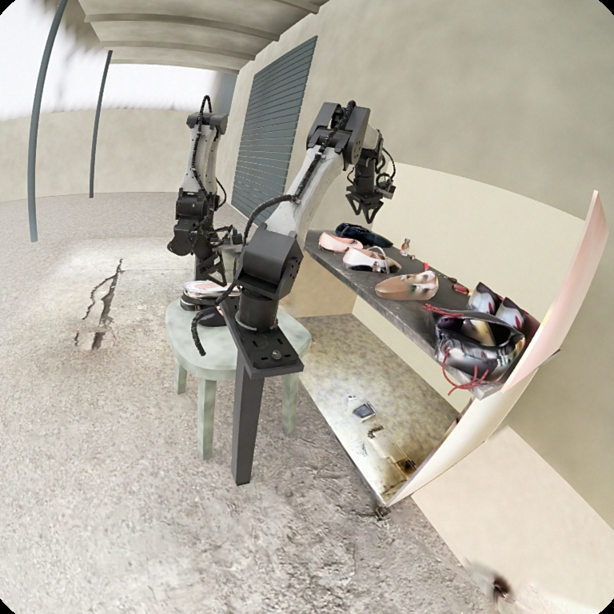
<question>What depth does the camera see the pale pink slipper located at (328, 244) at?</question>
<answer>103.0 cm</answer>
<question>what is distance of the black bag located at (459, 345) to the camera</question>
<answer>49.3 cm</answer>
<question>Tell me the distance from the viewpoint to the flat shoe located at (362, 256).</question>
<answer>89.0 cm</answer>
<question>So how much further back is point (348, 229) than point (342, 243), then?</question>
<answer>17.0 cm</answer>
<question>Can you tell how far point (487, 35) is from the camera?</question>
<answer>80.7 cm</answer>
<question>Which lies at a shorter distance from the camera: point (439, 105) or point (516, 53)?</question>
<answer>point (516, 53)</answer>
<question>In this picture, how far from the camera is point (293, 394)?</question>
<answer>81.8 cm</answer>
